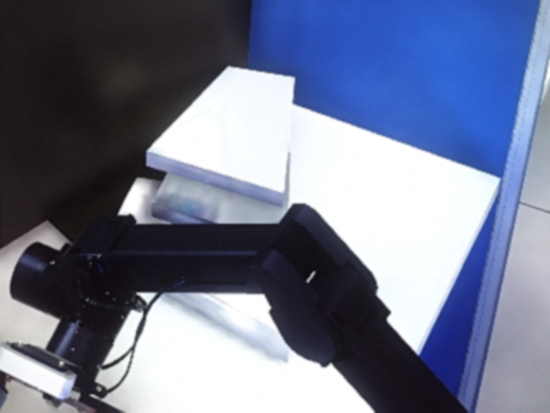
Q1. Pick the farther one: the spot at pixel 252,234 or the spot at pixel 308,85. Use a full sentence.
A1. Measured from the camera, the farther of the spot at pixel 252,234 and the spot at pixel 308,85 is the spot at pixel 308,85.

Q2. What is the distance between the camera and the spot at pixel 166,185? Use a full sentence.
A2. The distance from the camera to the spot at pixel 166,185 comes out to 2.80 m.

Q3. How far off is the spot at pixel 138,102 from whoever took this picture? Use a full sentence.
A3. The camera is separated from the spot at pixel 138,102 by 2.81 m.

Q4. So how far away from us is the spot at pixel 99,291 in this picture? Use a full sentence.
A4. Seen from the camera, the spot at pixel 99,291 lies at a depth of 2.54 m.

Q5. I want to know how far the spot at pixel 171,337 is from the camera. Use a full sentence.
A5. From the viewpoint of this photo, the spot at pixel 171,337 is 2.77 m away.

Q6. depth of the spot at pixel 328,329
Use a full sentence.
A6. The spot at pixel 328,329 lies at roughly 2.39 m from the camera.

